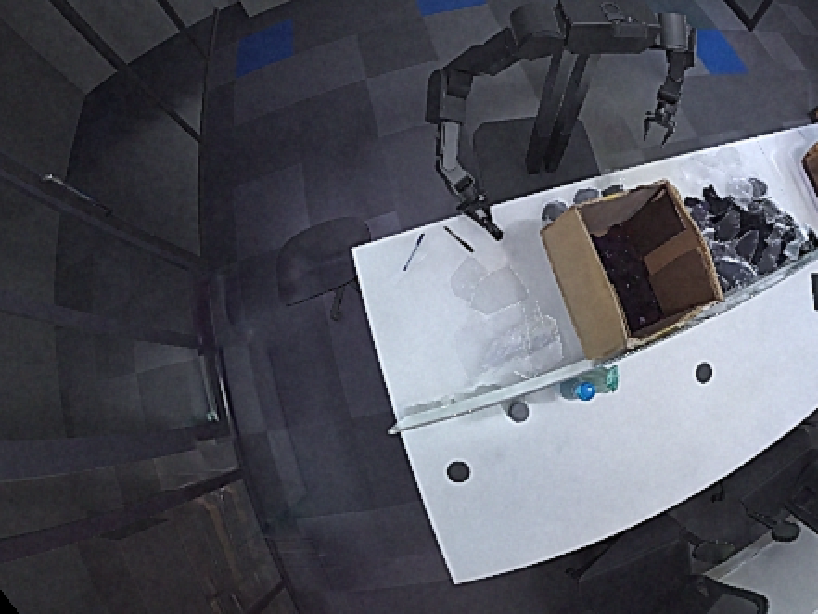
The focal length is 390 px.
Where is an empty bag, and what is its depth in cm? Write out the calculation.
Position in the image: (536, 351)
Edges: (489, 374), (558, 333)
Size in pixels = √((558 − 489)² + (374 − 333)²) = 80 px
True size ≈ 22.9 cm
Depth = focal length × true size / size in pixels = 390 × 22.9 / 80 = 111.6 cm
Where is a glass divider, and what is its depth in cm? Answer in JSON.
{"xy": [421, 423], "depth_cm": 82.3}
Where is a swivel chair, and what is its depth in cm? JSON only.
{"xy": [331, 268], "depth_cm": 152.7}
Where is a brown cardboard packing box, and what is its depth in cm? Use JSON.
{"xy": [664, 253], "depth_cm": 108.4}
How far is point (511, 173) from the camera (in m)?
1.86
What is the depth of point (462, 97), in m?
1.14
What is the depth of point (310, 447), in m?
1.78
